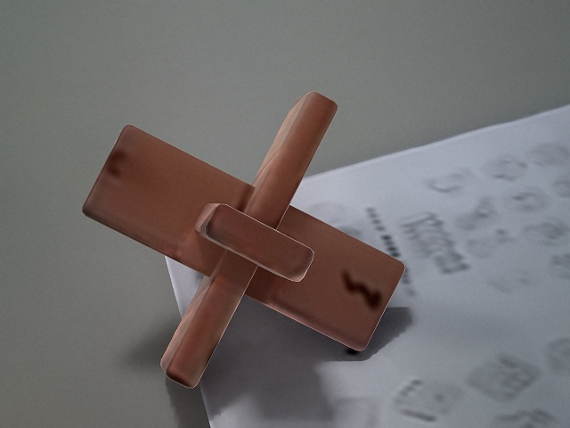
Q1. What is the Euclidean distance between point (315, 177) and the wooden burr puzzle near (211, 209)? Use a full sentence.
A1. The Euclidean distance from point (315, 177) to the wooden burr puzzle near (211, 209) measures 114 millimeters.

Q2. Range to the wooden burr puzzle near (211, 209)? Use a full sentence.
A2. The range from the camera to the wooden burr puzzle near (211, 209) is 407 millimeters.

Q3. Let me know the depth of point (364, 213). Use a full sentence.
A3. Measured from the camera, point (364, 213) is 498 millimeters away.

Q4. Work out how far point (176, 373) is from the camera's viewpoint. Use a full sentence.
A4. Point (176, 373) has a depth from the camera of 426 millimeters.

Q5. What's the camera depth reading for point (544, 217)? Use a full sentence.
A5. Looking through the camera, point (544, 217) is about 483 millimeters away.

